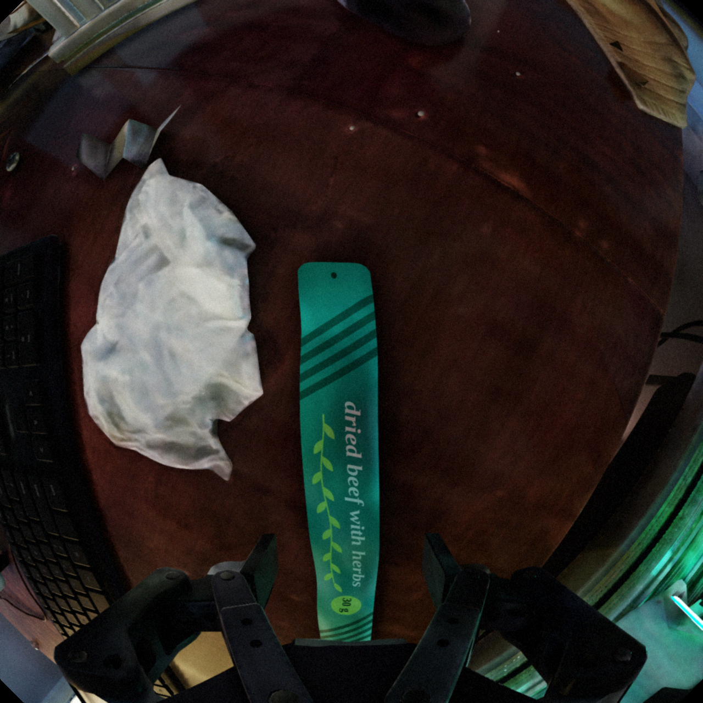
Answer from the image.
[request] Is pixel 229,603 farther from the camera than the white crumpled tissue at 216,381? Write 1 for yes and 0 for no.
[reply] 0
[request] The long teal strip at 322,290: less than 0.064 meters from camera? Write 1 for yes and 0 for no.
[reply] 0
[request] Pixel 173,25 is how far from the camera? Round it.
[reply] Looks like 0.14 meters.
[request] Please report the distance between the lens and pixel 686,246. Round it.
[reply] Its depth is about 0.88 meters.
